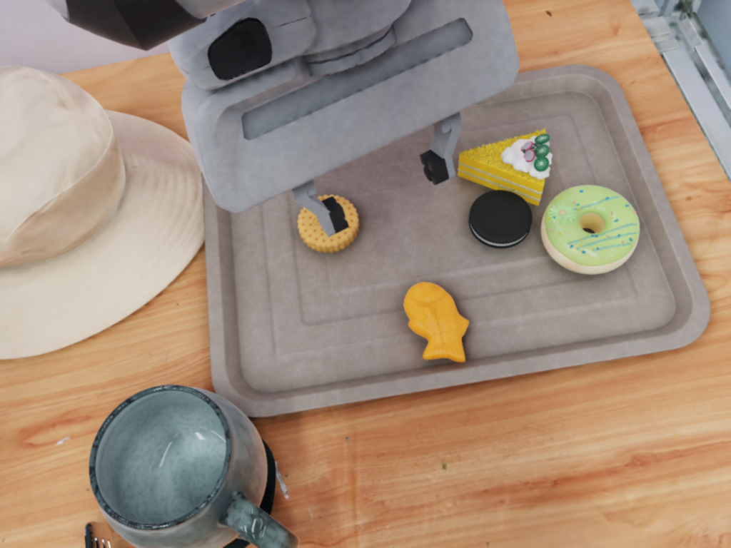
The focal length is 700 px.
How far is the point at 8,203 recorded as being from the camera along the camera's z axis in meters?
0.442

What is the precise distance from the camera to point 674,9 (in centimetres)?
69.0

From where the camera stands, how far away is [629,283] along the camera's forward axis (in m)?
0.505

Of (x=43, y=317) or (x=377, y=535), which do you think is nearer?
(x=377, y=535)

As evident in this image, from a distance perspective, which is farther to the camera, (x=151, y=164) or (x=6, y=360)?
(x=151, y=164)

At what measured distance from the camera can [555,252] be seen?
1.641ft

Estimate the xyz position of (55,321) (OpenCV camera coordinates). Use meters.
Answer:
(-0.228, 0.035, 0.513)

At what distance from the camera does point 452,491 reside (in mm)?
450

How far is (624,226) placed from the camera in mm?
494

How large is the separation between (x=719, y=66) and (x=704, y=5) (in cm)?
7.5

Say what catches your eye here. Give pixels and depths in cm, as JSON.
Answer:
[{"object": "black round toy sweet", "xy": [488, 218], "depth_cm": 52.6}, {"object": "green round toy pastry", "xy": [585, 254], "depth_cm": 48.8}, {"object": "yellow toy cake", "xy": [524, 159], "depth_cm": 51.9}, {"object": "grey cup", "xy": [168, 490], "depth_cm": 45.5}, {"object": "orange toy pastry", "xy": [439, 323], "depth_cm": 48.6}]

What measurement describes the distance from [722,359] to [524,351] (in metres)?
0.134

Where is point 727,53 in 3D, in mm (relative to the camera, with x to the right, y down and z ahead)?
(344, -210, 662)

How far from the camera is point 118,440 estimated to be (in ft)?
1.410

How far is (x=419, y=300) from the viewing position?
49.3 centimetres

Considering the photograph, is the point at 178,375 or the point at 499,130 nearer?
the point at 178,375

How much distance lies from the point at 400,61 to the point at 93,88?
1.197ft

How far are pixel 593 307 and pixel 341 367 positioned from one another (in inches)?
7.29
